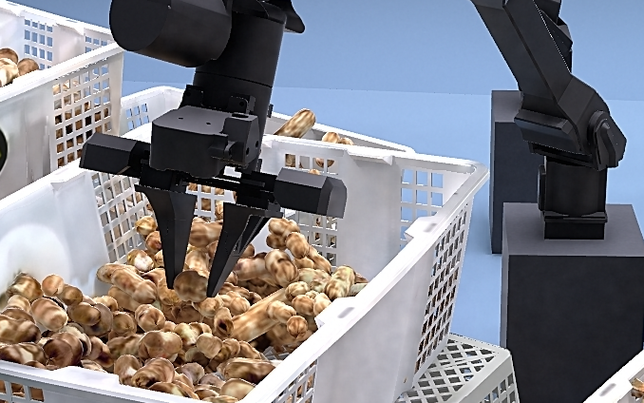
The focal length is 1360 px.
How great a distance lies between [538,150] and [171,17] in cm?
59.2

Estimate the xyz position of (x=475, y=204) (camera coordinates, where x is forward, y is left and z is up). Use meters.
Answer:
(1.979, -0.224, -0.005)

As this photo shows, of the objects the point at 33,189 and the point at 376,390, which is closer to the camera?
the point at 376,390

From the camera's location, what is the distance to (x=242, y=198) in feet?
3.160

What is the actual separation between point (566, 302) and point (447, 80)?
124.6 cm

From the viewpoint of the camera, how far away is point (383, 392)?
107.1 centimetres

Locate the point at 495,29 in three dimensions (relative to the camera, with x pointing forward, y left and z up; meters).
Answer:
(1.233, -0.159, 0.157)

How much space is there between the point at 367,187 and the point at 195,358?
0.727ft

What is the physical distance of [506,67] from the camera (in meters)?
2.638

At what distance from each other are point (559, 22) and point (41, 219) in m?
0.875

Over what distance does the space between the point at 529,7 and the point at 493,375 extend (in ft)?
1.089

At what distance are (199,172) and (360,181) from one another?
0.345 meters

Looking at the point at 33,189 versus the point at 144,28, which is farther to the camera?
the point at 33,189

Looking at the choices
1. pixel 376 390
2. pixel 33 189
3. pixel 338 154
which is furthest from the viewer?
pixel 338 154

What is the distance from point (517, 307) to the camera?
1.373 metres

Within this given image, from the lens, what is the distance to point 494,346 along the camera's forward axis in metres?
1.223

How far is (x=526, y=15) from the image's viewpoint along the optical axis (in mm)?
1217

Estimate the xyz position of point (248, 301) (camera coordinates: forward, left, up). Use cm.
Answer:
(120.4, 6.5, -8.8)

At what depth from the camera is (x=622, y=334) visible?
137.4 centimetres

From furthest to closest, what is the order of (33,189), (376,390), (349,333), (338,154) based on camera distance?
(338,154) > (33,189) > (376,390) > (349,333)

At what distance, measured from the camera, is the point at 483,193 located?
2020 millimetres

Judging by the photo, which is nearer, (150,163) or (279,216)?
(150,163)

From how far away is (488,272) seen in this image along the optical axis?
69.33 inches
